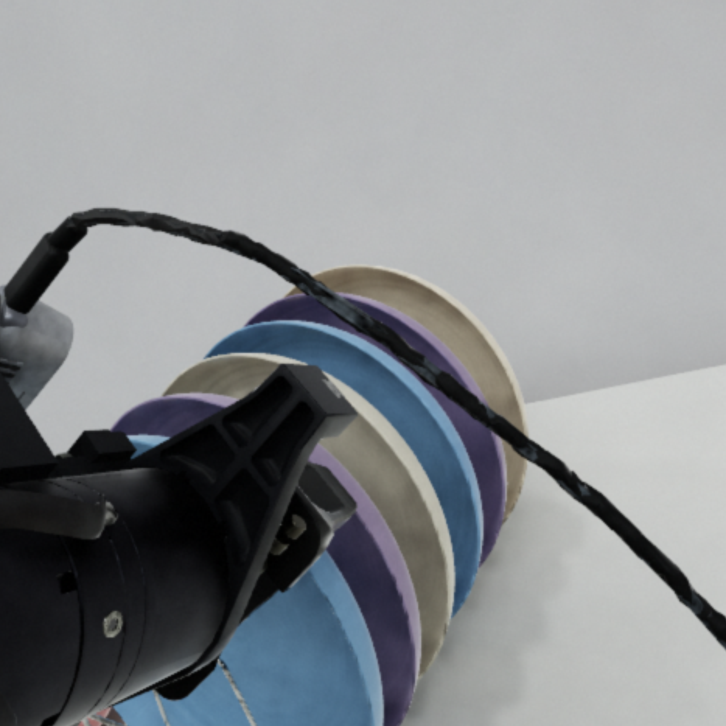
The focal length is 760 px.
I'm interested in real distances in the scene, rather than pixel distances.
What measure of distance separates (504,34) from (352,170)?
0.506 feet

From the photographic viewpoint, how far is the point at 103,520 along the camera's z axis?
0.17 m

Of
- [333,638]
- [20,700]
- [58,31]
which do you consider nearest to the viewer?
[20,700]

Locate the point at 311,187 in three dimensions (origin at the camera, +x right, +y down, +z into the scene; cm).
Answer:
(-4.2, -14.4, 61.1)

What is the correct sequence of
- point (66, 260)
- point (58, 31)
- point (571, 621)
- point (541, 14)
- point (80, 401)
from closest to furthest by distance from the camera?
point (66, 260), point (571, 621), point (541, 14), point (58, 31), point (80, 401)

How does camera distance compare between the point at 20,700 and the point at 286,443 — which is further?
the point at 286,443

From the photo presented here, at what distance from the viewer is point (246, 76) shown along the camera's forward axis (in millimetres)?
583

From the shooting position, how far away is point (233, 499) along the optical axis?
0.21 metres

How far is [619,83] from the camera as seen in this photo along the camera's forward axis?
514 mm

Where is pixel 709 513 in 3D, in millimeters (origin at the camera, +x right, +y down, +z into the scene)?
(203, 88, 445)

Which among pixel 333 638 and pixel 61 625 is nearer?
pixel 61 625

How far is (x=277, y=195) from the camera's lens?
0.62m

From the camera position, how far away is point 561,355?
62.2cm

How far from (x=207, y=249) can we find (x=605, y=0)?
1.233 feet

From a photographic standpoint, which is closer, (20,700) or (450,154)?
(20,700)

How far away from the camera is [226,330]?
0.70m

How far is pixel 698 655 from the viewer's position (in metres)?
0.37

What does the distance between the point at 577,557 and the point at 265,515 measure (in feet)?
1.00

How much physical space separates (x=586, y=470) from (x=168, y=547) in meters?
0.40

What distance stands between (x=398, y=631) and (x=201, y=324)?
0.41m

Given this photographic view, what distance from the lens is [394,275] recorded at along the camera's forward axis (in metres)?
0.46

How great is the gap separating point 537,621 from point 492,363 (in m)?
0.14

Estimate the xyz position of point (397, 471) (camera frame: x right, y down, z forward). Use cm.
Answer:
(1.7, 5.4, 37.9)
